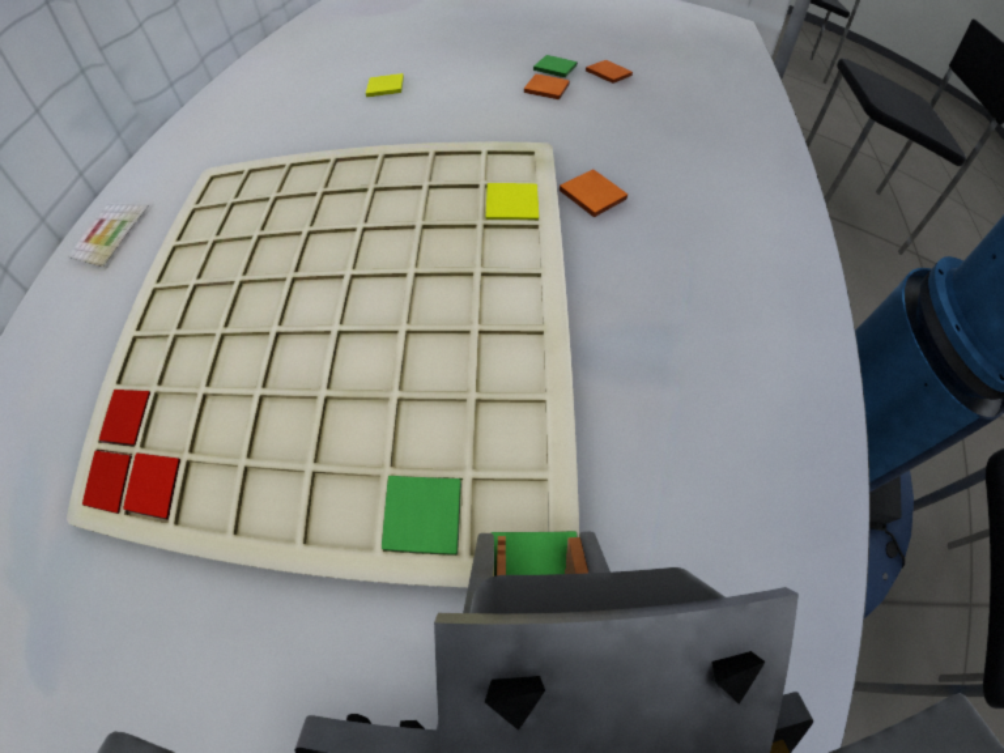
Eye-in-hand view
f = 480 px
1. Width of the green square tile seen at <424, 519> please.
approximately 2.5 centimetres
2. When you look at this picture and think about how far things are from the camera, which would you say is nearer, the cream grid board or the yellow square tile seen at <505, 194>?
the cream grid board
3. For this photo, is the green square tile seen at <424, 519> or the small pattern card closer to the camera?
the green square tile
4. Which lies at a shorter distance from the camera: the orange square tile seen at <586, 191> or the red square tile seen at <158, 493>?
the red square tile
